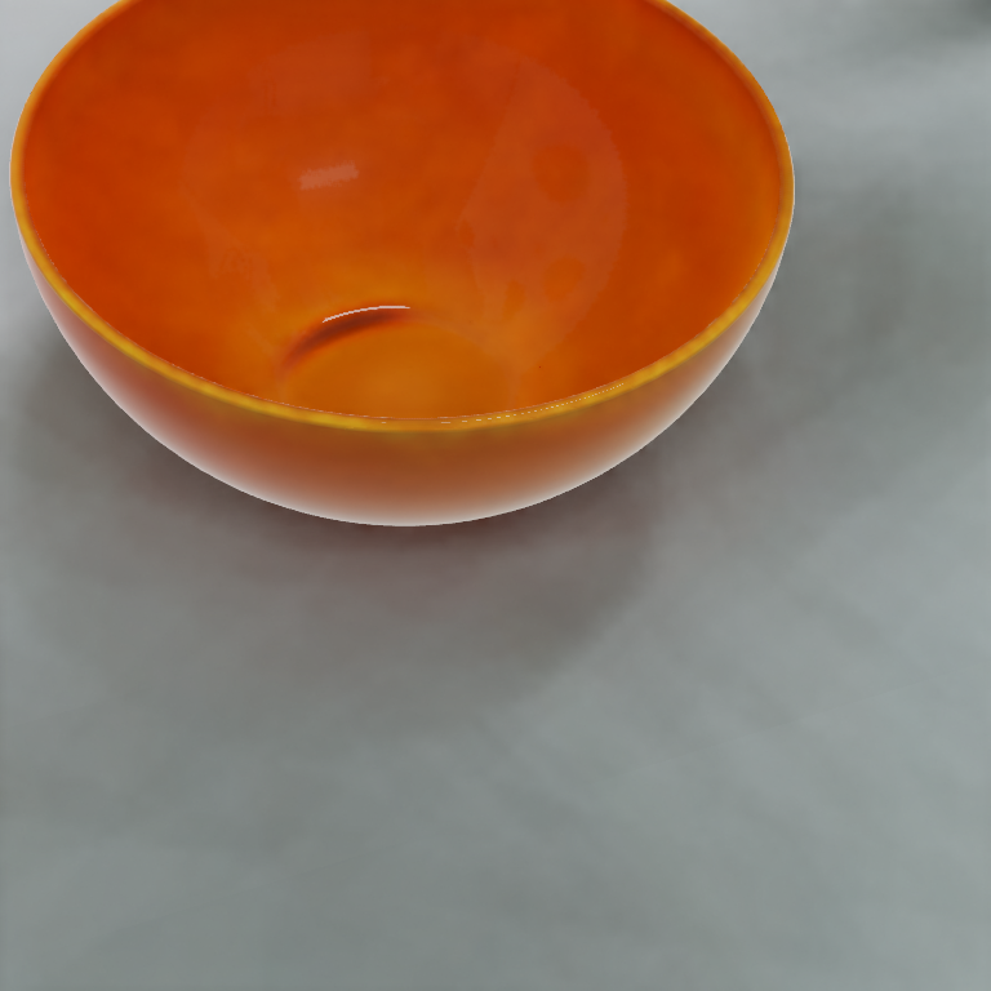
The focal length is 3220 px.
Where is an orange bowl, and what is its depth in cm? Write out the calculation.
Location: (445, 354)
Edge pixels: (27, 263), (779, 263)
Apparent size = 779 - 27 = 752 px
True size ≈ 11.0 cm
Distance from the camera = focal length · true size / apparent size = 3220 · 11.0 / 752 = 47.1 cm
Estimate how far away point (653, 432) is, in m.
0.460
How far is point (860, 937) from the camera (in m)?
0.442
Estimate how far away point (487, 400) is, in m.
0.507
